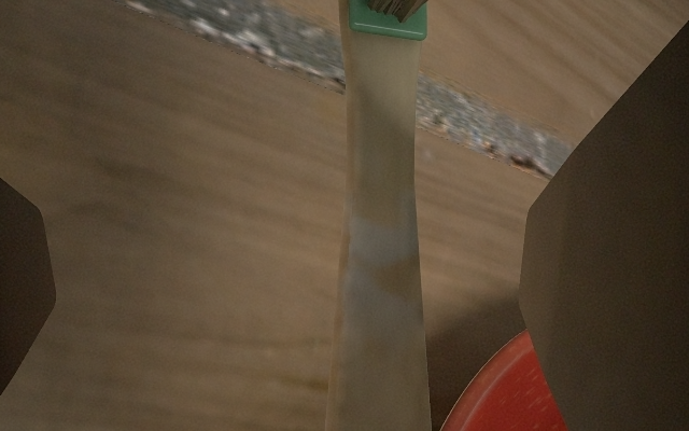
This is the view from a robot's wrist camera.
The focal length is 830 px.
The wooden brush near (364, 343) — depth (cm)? ~8.8 cm.
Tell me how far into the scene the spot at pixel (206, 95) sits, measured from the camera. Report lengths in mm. ~231 mm.
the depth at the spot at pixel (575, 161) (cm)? ~7.0 cm.
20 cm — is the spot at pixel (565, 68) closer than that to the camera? Nope.
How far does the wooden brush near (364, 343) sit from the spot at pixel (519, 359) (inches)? ~5.3 in.
